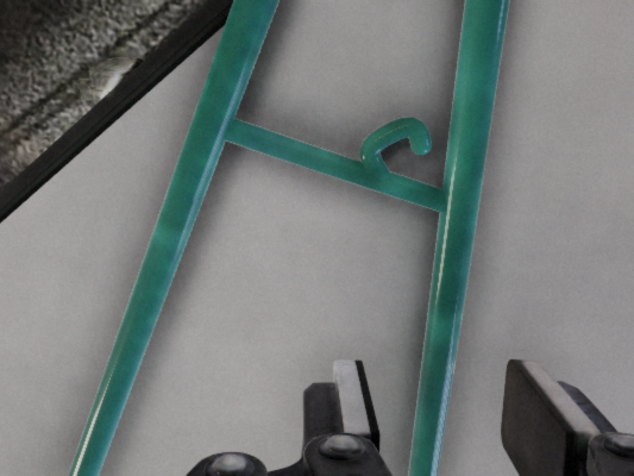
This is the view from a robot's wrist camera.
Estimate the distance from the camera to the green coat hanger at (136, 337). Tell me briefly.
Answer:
Somewhere near 16.7 centimetres.
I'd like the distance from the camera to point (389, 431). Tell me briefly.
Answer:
Roughly 20.2 centimetres.
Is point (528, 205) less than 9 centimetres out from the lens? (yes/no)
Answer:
No.
